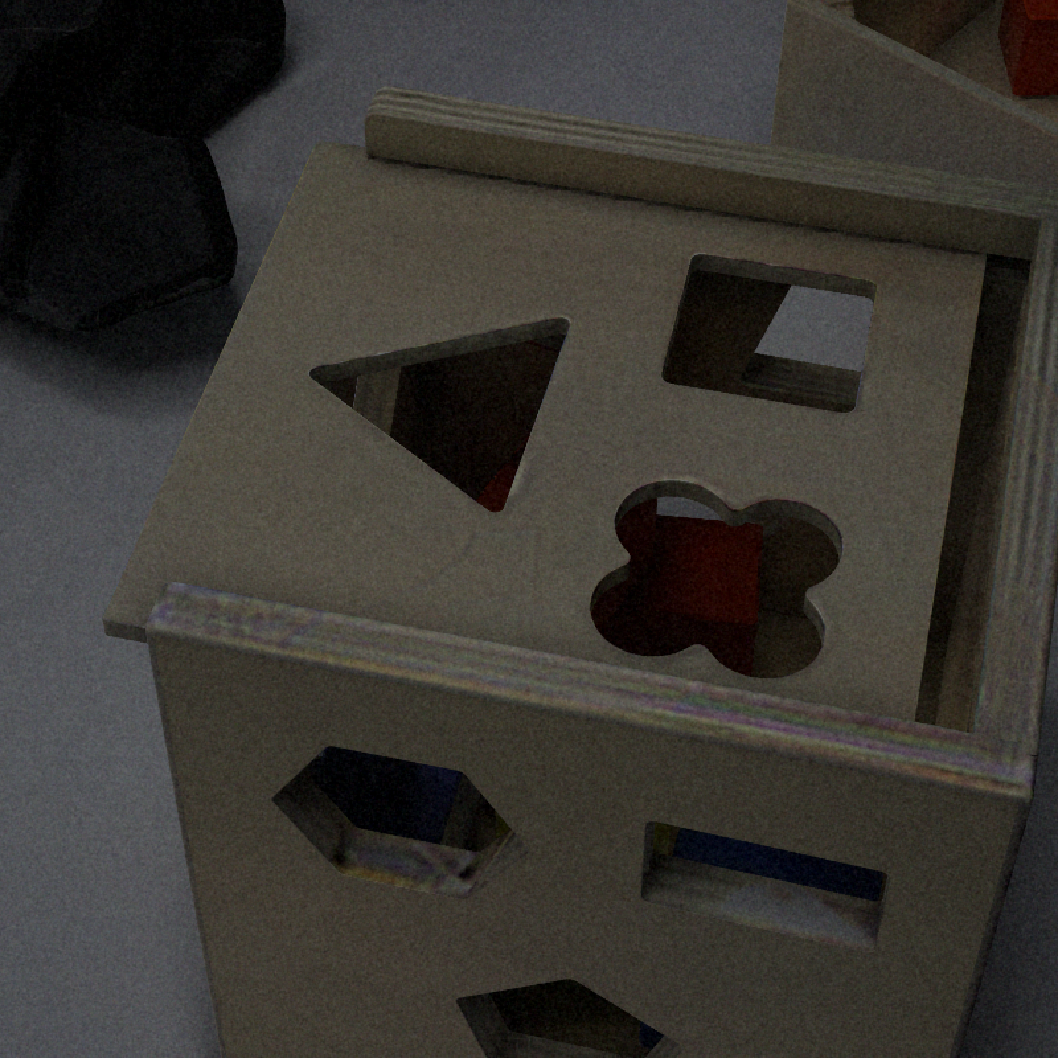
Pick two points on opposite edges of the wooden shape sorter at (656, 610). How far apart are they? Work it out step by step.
Physical size: about 15.1 cm
Edges: (130, 552), (1049, 654)
Size in pixels = sqrt((1049 - 130)^2 + (654 - 552)^2) = 925 px
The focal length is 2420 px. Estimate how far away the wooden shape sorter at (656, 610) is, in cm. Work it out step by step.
Depth = focal length * physical size / size in pixels = 2420 * 15.1 / 925 = 39.5 cm
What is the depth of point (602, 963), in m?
0.42
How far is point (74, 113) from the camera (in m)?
0.63
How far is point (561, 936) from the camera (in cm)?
41.8
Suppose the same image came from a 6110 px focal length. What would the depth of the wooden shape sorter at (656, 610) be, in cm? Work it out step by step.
Depth = focal length * physical size / size in pixels = 6110 * 15.1 / 925 = 99.7 cm
